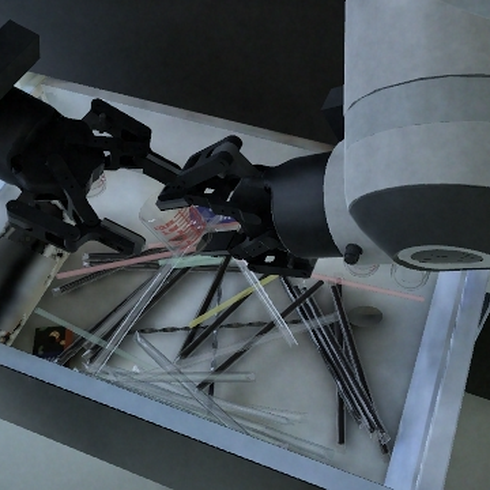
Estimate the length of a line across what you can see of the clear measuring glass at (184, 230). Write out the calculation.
Real span ≈ 6.5 cm
Endpoints: (150, 196), (203, 249)
Span in the image = √((203 − 150)² + (249 − 196)²) = 75 px
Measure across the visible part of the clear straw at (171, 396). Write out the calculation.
Real span ≈ 10.0 cm
Endpoints: (109, 374), (206, 409)
Span in the image = √((206 − 109)² + (409 − 374)²) = 103 px
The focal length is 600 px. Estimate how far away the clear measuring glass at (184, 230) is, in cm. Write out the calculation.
Depth = focal length × real span ÷ span in the image = 600 × 6.5 ÷ 75 = 52.0 cm
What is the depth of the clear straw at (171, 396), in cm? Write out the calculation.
Depth = focal length × real span ÷ span in the image = 600 × 10.0 ÷ 103 = 58.3 cm
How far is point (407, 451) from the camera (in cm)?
52.1
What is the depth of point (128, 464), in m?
0.567
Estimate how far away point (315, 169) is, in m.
0.399
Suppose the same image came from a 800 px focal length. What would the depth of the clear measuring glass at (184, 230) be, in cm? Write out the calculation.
Depth = focal length × real span ÷ span in the image = 800 × 6.5 ÷ 75 = 69.3 cm
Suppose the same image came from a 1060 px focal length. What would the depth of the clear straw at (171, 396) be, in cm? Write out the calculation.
Depth = focal length × real span ÷ span in the image = 1060 × 10.0 ÷ 103 = 102.9 cm
